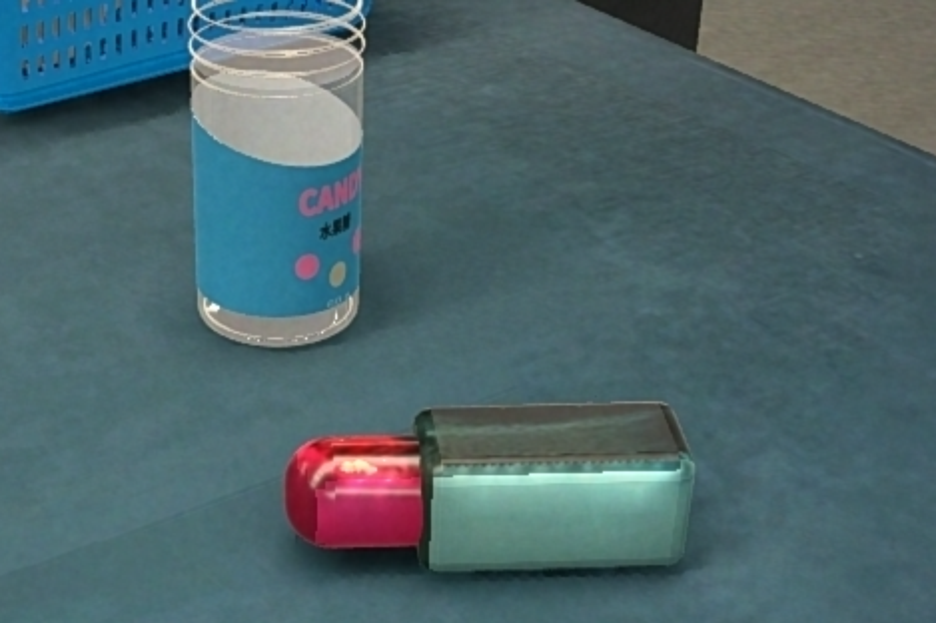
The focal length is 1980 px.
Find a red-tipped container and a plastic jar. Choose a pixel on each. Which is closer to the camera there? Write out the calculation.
Red-tipped container: at (559, 518), depth: about 53.1 cm
Plastic jar: at (274, 130), depth: about 60.4 cm
Depths: 53.1 < 60.4
Closer to the camera: red-tipped container
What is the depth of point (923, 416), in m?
0.611
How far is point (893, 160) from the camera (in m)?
0.769
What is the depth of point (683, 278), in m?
0.689
